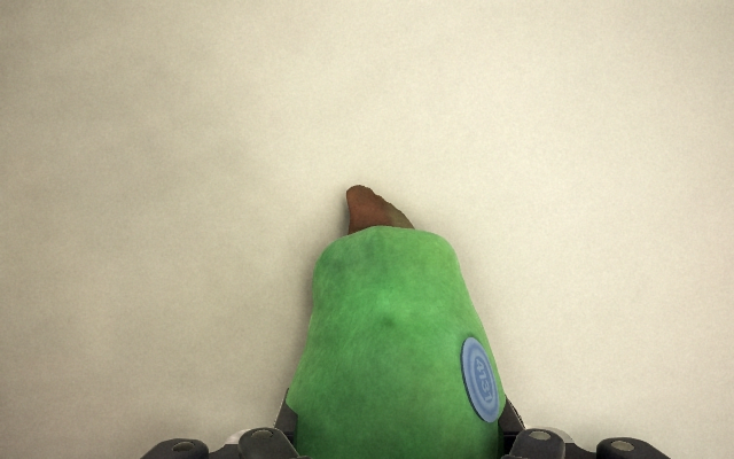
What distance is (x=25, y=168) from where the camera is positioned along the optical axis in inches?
8.11

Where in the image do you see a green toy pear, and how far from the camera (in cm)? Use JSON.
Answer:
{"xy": [415, 396], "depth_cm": 15.4}

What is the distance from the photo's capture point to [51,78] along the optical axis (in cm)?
20.3

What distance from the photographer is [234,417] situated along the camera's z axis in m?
0.215

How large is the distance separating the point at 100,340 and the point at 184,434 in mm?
44

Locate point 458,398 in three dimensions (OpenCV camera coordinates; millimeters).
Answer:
(24, 44, 158)

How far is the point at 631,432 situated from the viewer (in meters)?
0.216

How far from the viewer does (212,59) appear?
0.665ft

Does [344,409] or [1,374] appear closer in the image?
[344,409]

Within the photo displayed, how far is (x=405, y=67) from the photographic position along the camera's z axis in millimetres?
203

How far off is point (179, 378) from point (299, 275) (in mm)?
56

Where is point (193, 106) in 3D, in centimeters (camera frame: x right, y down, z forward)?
(-5.8, -4.1, 20.4)

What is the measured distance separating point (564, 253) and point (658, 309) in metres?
0.039

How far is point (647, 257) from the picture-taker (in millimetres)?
210

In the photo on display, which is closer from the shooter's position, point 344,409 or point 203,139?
point 344,409

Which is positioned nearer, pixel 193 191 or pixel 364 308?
pixel 364 308

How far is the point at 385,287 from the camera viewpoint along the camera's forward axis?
173mm

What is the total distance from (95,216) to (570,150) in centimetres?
16.3
